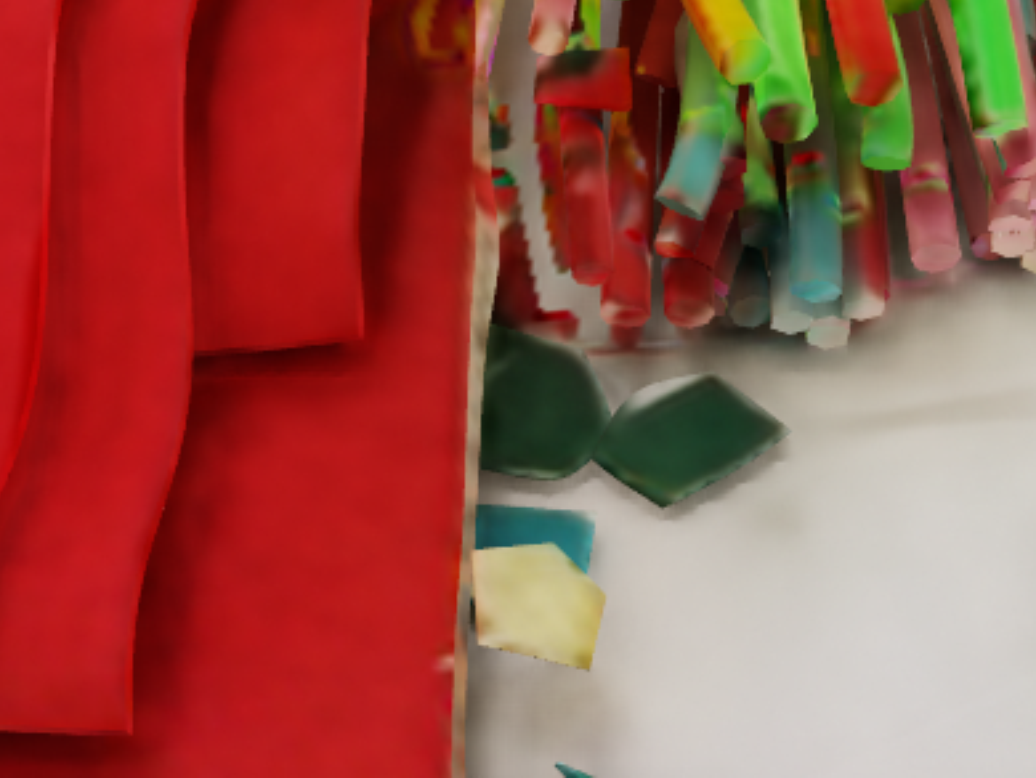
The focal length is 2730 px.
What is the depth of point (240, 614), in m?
0.335
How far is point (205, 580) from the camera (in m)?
0.339
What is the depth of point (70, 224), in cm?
35.7
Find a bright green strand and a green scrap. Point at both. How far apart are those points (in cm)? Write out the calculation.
Bright green strand: pixel (1002, 70), depth ≈ 34.0 cm
Green scrap: pixel (734, 431), depth ≈ 35.2 cm
Offset in the image plane ≈ 5.6 cm
Depth offset = 35.2 − 34.0 = 1.2 cm
Total distance = √(offset in the image plane² + depth offset²) = √(5.6² + 1.2²) = 5.7 cm
